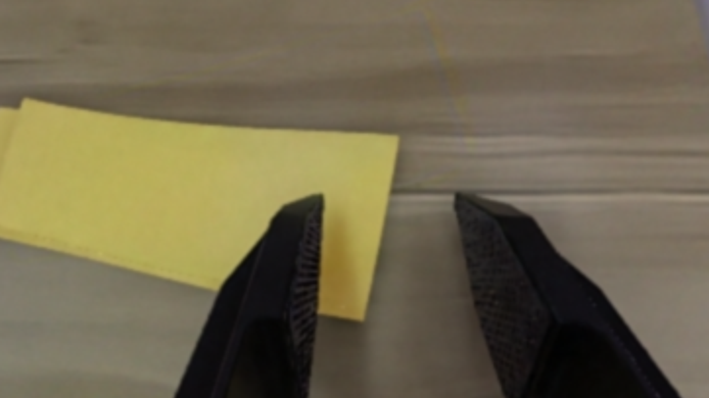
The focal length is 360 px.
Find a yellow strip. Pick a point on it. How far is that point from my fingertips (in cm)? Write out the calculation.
Where the fingertips would meet: pixel (384, 200), depth ≈ 10.4 cm
Yellow strip: pixel (204, 197), depth ≈ 12.8 cm
Forward = object depth - fingertip depth = 12.8 - 10.4 = 2.4 cm
Right of the fingertips ≈ -6.1 cm
Down from the fingertips ≈ 0.1 cm
Total distance = sqrt(forward^2 + right^2 + down^2) = sqrt(2.4^2 + (-6.1)^2 + 0.1^2) = 6.6 cm
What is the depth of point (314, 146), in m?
0.130
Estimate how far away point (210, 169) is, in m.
0.131
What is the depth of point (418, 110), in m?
0.135
